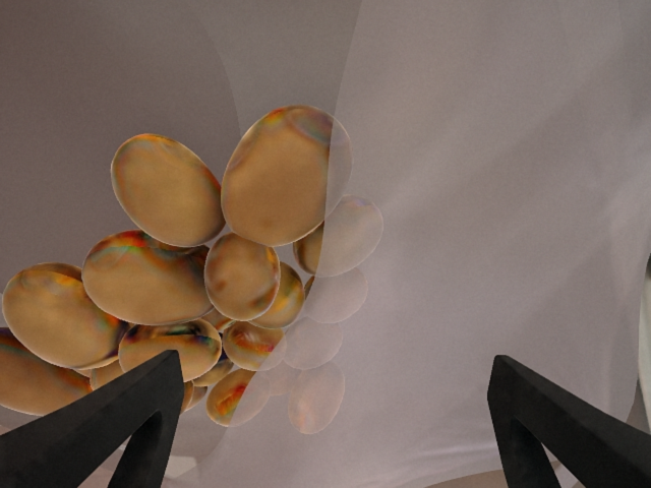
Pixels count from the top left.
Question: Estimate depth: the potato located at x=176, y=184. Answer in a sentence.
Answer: The image puts the potato located at x=176, y=184 at a depth of 21.0 centimeters.

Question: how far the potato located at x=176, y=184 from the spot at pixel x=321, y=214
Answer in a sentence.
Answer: The Euclidean distance from the potato located at x=176, y=184 to the spot at pixel x=321, y=214 measures 6.8 centimeters.

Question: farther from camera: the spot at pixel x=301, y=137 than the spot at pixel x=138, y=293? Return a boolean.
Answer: false

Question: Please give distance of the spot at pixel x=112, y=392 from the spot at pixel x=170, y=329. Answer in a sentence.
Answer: The distance separating the spot at pixel x=112, y=392 and the spot at pixel x=170, y=329 is roughly 18.3 centimeters.

